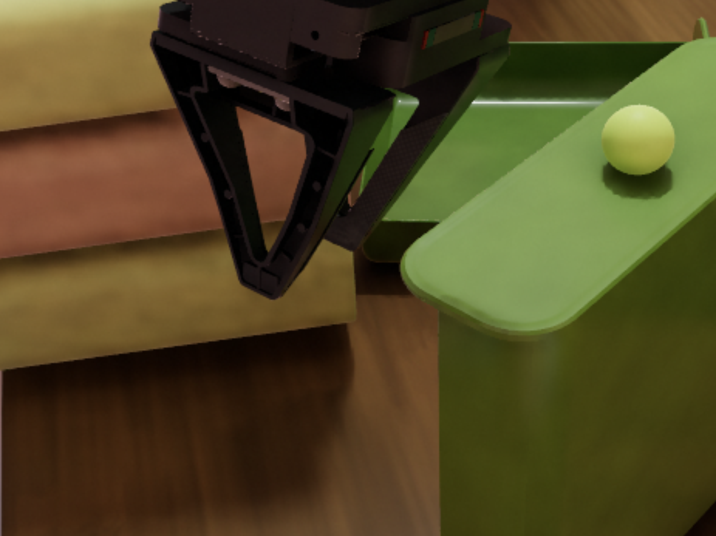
<question>Say which is more distant from the camera: the green drawer at (583, 400) or the point at (36, 441).</question>
<answer>point at (36, 441)</answer>
<question>How far apart are the green drawer at (583, 400) and the point at (36, 441) in real space, point to point? (in mm) Just the number.</question>
<answer>314</answer>
<question>Which has the lower depth value, the point at (439, 373) or the point at (421, 76)?</question>
<answer>point at (421, 76)</answer>
<question>what depth is the point at (702, 413) at
(in mm) Just the number.</question>
<answer>541</answer>
<question>is the point at (87, 125) closer than 200 mm to the camera
Write 1 for yes and 0 for no.</question>
<answer>0</answer>
<question>Judging from the image, how far is the point at (439, 373) from the point at (702, 413)? (in mm) Just the number.</question>
<answer>147</answer>
